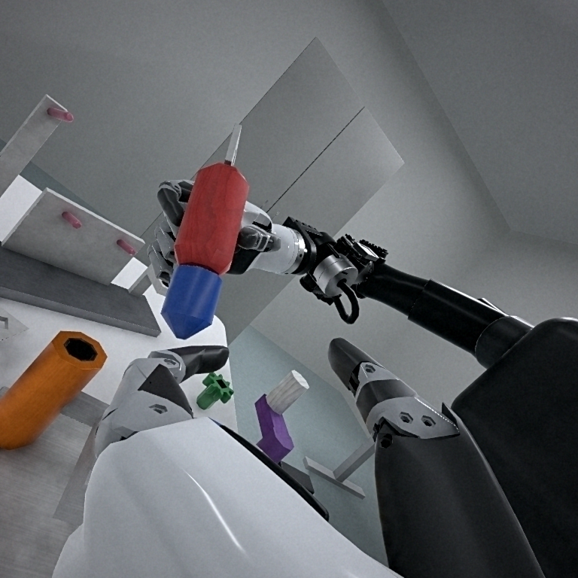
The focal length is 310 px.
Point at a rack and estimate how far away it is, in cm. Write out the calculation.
Location: (74, 277)
Opposite edges: (73, 316), (99, 216)
Size in pixels = √((99 - 73)² + (316 - 216)²) = 103 px
Real size ≈ 13.1 cm
Depth = focal length · real size / size in pixels = 310 · 13.1 / 103 = 39.4 cm
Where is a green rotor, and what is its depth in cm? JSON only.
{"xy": [217, 385], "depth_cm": 42.7}
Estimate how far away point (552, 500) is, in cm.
31.1
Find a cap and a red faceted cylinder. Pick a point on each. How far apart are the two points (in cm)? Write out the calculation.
Cap: pixel (196, 296), depth ≈ 18.0 cm
Red faceted cylinder: pixel (205, 218), depth ≈ 19.3 cm
Difference across the image ≈ 4.8 cm
Depth difference = 19.3 - 18.0 = 1.3 cm
Distance = √(difference across the image² + depth difference²) = √(4.8² + 1.3²) = 5.0 cm
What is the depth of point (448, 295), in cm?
55.0
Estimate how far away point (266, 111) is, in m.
1.768
